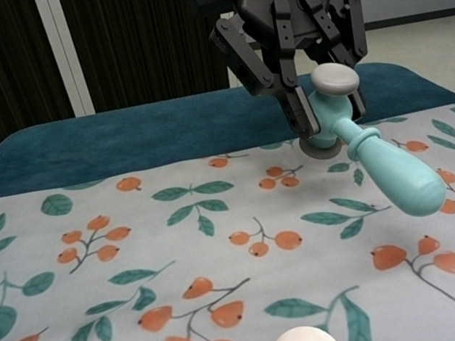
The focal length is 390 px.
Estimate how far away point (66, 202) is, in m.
0.40
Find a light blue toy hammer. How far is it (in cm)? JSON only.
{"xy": [408, 184], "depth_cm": 23.8}
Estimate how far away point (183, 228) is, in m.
0.34
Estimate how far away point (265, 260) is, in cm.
29.9
